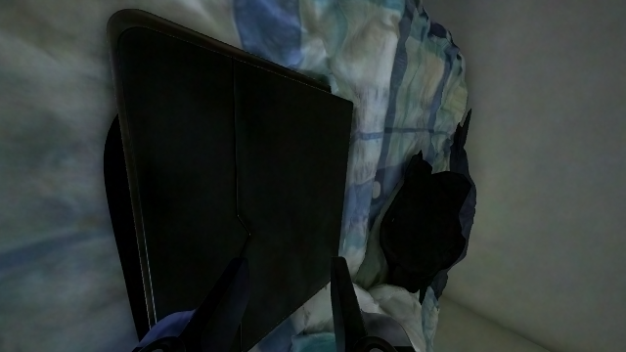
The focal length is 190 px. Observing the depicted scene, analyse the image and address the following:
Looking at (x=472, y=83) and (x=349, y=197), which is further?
(x=472, y=83)

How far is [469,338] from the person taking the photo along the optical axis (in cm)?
101.4

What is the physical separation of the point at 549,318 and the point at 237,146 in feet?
5.26

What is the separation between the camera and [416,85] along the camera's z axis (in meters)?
0.40

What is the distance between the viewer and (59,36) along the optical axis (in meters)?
0.09

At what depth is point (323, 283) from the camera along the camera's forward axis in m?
0.28

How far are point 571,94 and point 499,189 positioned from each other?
16.99 inches

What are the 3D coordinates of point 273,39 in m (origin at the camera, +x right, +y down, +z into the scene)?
(-0.033, -0.115, 0.156)

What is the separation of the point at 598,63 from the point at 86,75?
4.186 ft

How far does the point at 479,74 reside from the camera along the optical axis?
2.797 feet

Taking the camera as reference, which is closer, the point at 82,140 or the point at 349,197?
the point at 82,140

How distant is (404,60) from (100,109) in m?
0.41

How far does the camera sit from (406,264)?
1.205 feet

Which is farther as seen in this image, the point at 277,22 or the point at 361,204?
the point at 361,204

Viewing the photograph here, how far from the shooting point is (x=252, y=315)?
18.6 centimetres

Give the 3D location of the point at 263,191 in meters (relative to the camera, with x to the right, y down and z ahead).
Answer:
(-0.045, 0.014, 0.170)

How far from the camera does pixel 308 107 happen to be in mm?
193
